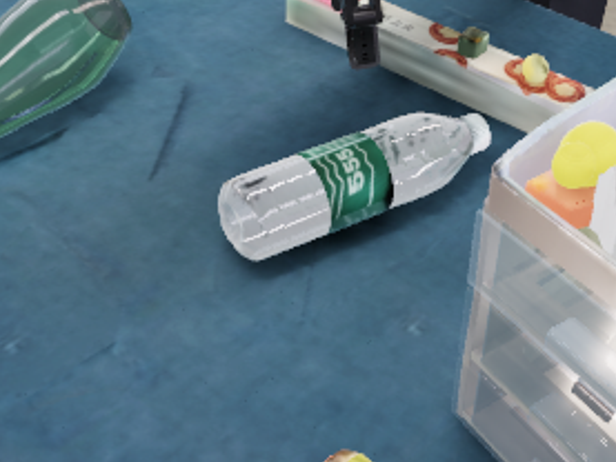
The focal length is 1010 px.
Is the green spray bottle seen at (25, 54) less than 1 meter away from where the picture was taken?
Yep
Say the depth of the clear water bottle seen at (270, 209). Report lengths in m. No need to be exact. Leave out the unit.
0.69
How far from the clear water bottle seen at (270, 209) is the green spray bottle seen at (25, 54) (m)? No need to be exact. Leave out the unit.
0.25
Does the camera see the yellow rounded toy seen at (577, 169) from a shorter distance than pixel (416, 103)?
Yep
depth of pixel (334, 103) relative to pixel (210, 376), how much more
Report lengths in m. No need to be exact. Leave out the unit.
0.23
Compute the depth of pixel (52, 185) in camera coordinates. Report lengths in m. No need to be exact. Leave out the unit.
0.78
